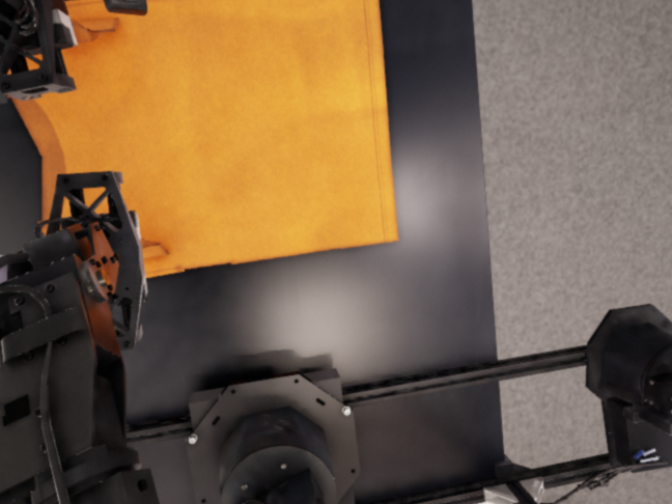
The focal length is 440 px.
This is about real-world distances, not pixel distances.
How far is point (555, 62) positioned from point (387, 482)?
4.318 feet

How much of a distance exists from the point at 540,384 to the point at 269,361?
1274 mm

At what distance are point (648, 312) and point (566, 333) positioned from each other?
3.211 ft

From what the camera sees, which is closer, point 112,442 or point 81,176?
point 112,442

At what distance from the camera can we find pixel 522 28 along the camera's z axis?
1.330 m

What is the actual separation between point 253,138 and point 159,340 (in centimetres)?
27.8

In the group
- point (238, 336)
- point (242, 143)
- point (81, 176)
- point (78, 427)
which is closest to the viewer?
point (78, 427)

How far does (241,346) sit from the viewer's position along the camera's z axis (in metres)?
0.559

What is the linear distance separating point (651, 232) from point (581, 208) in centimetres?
27.5

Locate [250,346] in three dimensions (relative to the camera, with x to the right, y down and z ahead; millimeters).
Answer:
(-112, 122, 562)

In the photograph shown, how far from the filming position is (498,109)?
1.357m

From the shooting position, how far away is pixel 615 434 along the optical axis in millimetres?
646

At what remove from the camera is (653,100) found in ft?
4.760

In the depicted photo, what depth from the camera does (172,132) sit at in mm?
497

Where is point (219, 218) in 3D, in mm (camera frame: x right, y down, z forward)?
(-144, -42, 523)

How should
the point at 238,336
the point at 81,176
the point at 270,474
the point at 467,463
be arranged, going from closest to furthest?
the point at 81,176
the point at 270,474
the point at 238,336
the point at 467,463

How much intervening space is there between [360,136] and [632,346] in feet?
1.444

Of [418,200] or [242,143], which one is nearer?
[242,143]

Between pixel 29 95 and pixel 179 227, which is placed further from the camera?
pixel 179 227

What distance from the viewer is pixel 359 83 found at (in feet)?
1.737

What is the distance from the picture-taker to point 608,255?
1510 mm

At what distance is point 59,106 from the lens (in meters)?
0.469

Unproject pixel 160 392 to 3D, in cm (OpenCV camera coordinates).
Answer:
(-22.5, 17.8, 54.9)
